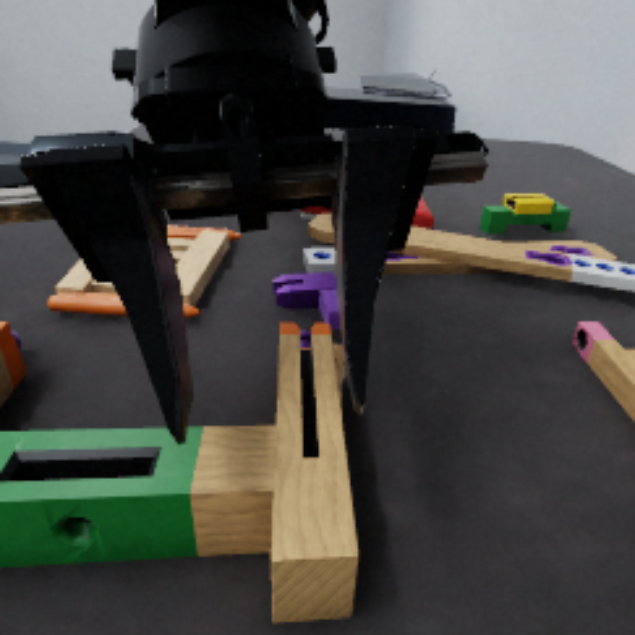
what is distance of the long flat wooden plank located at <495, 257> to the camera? Around 36.2 cm
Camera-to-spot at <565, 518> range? Around 18.8 cm
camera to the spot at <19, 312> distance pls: Around 31.3 cm
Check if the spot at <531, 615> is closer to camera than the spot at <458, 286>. Yes
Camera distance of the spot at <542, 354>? Around 28.7 cm
